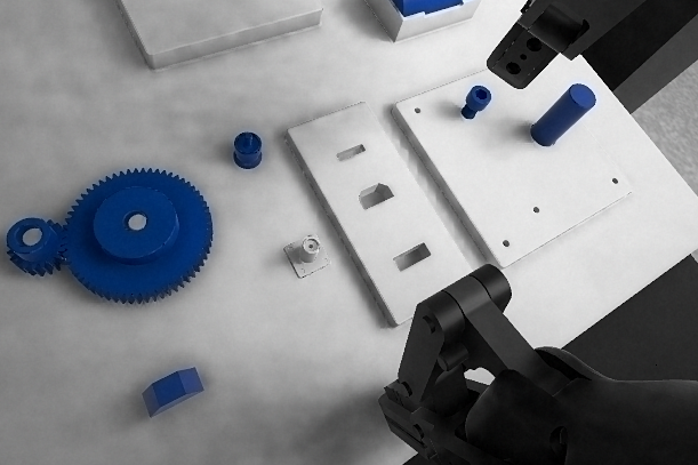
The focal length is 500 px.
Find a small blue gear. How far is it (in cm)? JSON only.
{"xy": [41, 259], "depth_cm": 21.0}
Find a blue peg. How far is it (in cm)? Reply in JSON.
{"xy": [576, 103], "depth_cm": 26.8}
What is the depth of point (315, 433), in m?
0.214
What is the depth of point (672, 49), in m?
0.572
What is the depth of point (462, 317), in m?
0.131
